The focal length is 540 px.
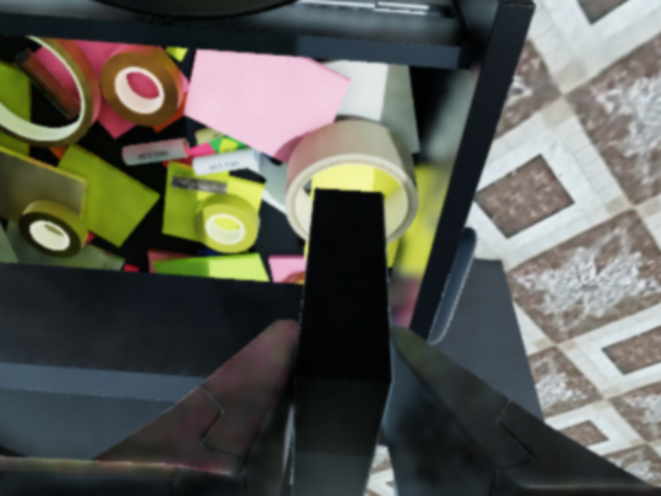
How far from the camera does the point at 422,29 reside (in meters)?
0.29

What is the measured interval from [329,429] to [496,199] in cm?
63.9

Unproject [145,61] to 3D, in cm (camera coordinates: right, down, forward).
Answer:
(-12.0, -12.0, 35.4)

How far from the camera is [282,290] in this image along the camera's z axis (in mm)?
140

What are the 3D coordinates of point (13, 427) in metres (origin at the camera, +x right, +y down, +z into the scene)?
(-0.111, 0.063, 0.182)

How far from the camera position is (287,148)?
388 mm

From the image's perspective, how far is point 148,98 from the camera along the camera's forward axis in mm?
388

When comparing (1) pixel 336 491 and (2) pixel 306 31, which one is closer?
(1) pixel 336 491

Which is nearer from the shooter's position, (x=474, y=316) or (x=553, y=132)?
(x=553, y=132)

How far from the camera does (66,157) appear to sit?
418 mm

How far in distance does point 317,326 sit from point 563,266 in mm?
744

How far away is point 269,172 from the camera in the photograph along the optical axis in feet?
1.41

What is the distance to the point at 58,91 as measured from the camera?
1.247ft

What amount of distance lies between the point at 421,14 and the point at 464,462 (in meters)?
0.28

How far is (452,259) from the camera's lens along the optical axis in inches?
13.38

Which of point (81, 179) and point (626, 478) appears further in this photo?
point (81, 179)

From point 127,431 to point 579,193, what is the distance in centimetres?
63.9
